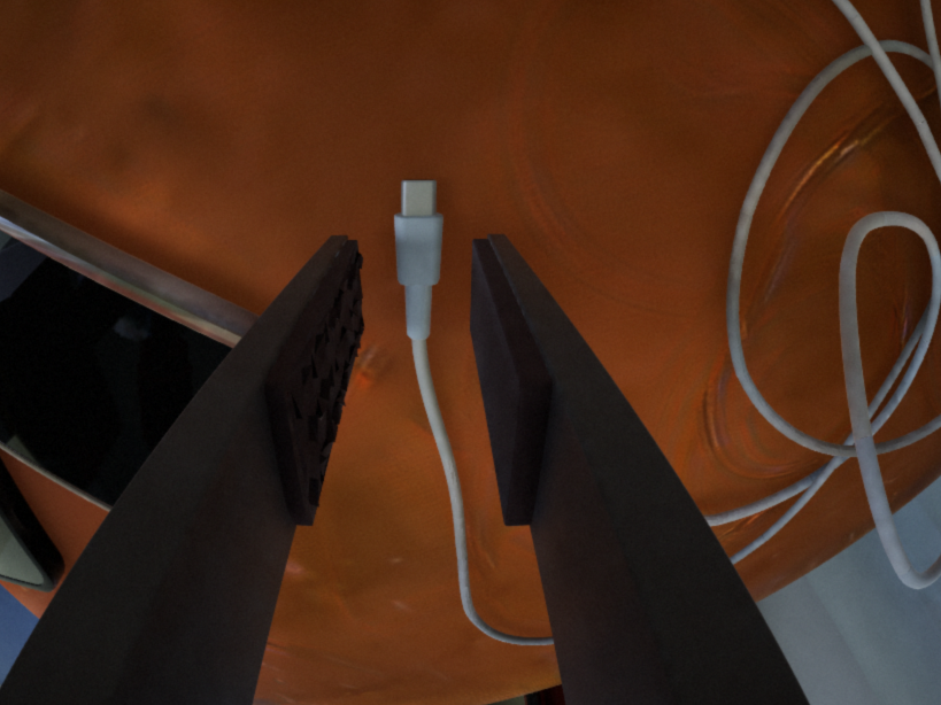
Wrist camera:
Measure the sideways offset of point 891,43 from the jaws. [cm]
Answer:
Relative to the jaws, the side-to-side position of point 891,43 is 12.5 cm to the right.
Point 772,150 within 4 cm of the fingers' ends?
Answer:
no
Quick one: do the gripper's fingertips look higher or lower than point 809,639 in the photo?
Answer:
In the photo, the gripper's fingertips appear higher than point 809,639.
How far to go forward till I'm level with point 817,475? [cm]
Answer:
The axial distance from the jaws to point 817,475 is 0.7 cm.
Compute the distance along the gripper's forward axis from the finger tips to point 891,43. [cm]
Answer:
Ignoring sideways offset, point 891,43 is ahead of the fingertips along the gripper's axis by 0.7 cm.
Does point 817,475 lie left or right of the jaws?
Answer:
Point 817,475 lies to the gripper's right.
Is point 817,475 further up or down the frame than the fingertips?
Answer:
In the frame, point 817,475 appears further down.
